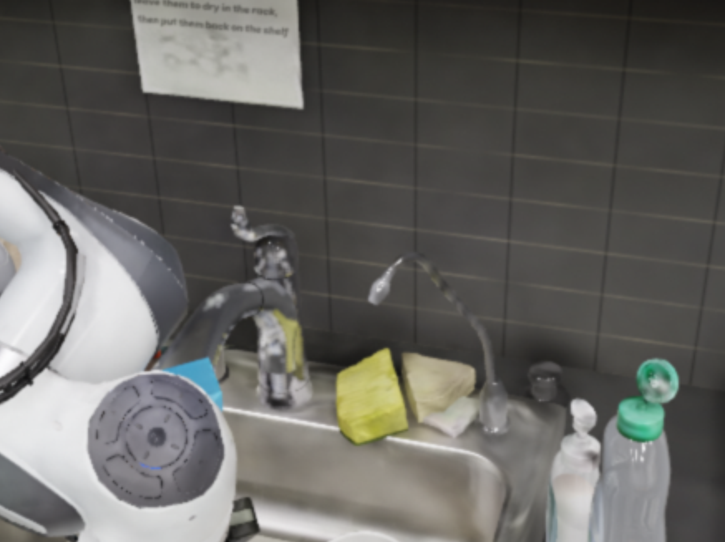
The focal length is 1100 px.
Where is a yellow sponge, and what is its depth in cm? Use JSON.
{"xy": [369, 405], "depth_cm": 105.2}
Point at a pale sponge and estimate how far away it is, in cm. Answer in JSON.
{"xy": [453, 383], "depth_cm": 107.4}
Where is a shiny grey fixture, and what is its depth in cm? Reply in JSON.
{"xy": [277, 249], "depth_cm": 102.0}
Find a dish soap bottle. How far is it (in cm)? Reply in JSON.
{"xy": [644, 471], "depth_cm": 73.1}
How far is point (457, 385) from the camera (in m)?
1.074
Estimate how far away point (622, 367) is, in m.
1.134
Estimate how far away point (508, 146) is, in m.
1.054
